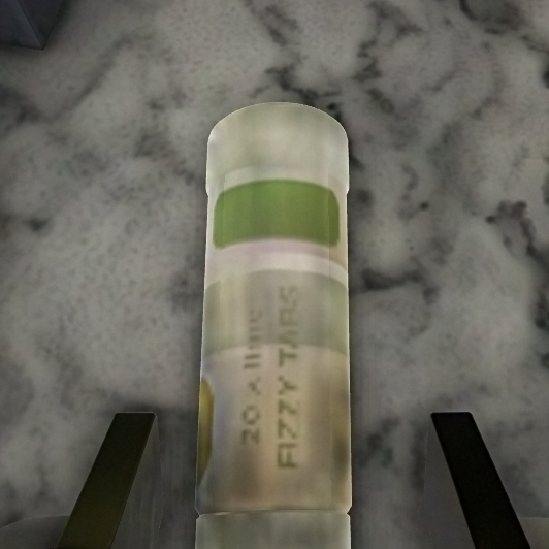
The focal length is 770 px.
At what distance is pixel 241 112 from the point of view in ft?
0.49

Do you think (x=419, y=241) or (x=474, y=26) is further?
(x=474, y=26)

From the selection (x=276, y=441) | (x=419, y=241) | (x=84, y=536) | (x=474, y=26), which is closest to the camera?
(x=84, y=536)

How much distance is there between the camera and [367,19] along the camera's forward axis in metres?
0.20

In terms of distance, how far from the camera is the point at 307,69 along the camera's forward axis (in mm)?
193

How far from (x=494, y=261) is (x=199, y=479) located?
8.2 cm

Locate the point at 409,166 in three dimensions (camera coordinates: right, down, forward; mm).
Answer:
(32, -26, 182)

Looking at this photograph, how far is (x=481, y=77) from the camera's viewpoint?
0.19m

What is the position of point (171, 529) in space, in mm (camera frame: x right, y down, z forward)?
(-20, 51, 153)

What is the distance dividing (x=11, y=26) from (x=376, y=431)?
13.0cm

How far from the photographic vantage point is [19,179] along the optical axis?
0.18 m

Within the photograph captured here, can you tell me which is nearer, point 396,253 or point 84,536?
point 84,536

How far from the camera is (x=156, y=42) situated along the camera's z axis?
0.20m

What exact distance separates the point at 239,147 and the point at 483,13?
0.296 feet

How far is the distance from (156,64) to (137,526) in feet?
0.40

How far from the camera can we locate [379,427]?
0.16m

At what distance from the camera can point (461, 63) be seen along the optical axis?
192 mm
